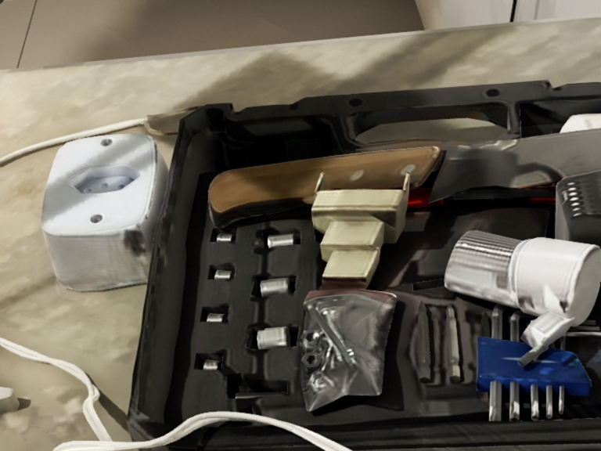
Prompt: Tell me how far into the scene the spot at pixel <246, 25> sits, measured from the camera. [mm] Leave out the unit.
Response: 2367

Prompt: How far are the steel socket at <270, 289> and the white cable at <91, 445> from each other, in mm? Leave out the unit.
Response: 154

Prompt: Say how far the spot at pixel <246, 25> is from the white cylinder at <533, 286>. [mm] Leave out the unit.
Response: 1911

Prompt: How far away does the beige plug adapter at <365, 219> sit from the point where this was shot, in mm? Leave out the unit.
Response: 584

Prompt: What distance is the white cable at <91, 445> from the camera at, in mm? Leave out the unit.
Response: 474

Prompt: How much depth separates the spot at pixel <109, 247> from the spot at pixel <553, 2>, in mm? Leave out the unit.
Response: 691

